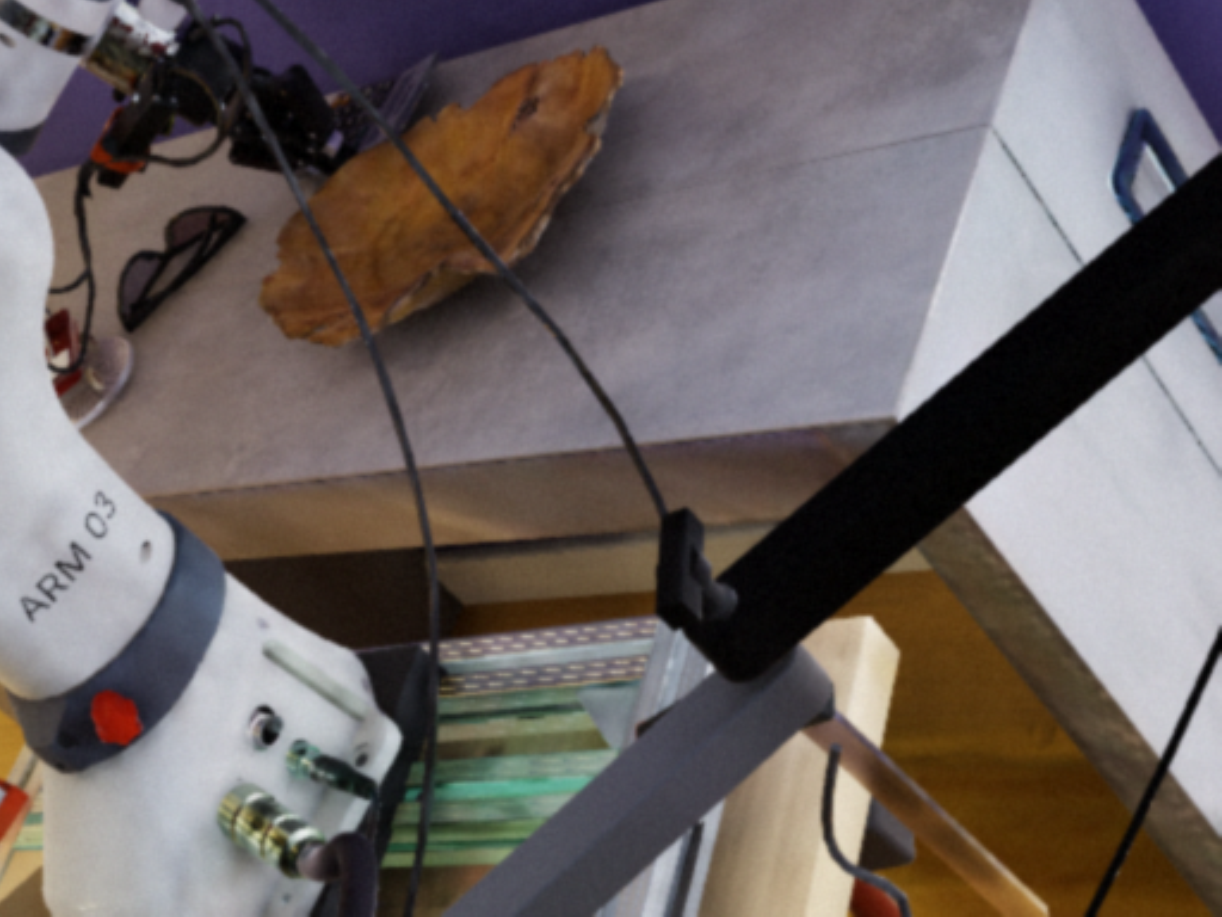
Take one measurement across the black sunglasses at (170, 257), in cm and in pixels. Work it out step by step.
True size ≈ 12.6 cm
Edge pixels: (117, 309), (226, 205)
Size in pixels = √((226 - 117)² + (309 - 205)²) = 151 px
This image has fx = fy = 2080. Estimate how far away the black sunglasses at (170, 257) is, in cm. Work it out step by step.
Distance = focal length × true size / size in pixels = 2080 × 12.6 / 151 = 173.6 cm
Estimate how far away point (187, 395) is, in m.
1.63
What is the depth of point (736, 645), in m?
0.58
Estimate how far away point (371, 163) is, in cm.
160.6
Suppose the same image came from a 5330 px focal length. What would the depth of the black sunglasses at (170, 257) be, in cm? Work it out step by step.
Distance = focal length × true size / size in pixels = 5330 × 12.6 / 151 = 444.8 cm
